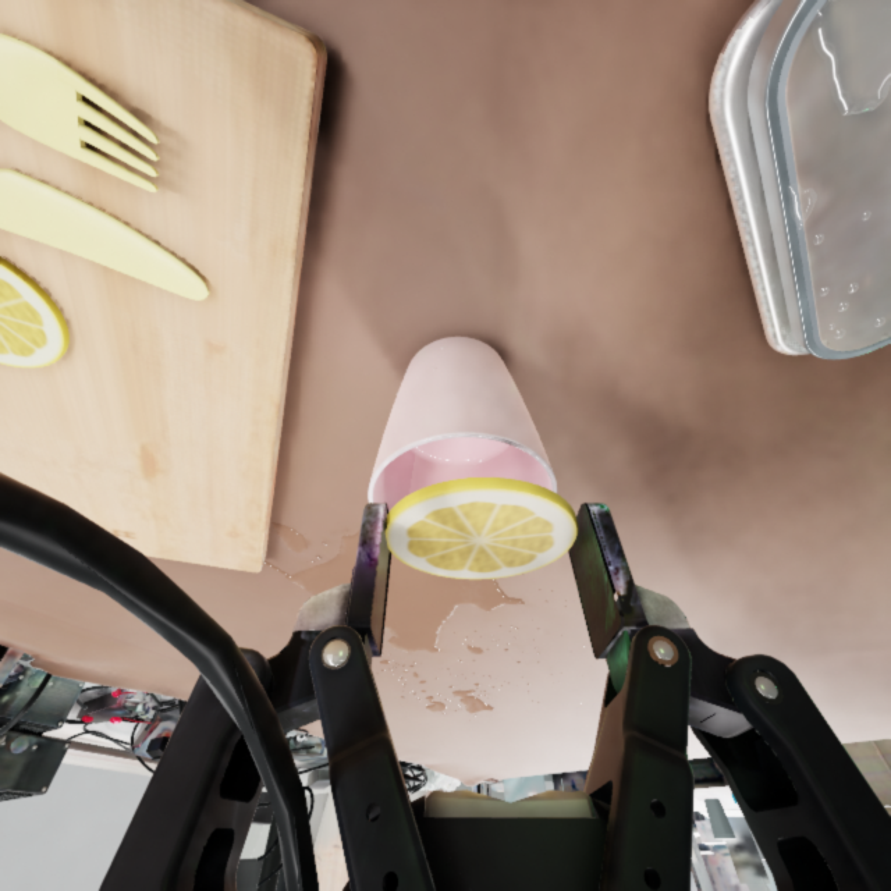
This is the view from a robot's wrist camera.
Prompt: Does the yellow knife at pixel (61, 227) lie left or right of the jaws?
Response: Left.

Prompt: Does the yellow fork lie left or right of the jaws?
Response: Left.

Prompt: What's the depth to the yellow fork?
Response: Around 13.4 cm.

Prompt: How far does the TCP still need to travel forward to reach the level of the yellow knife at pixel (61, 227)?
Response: Around 8.5 cm.

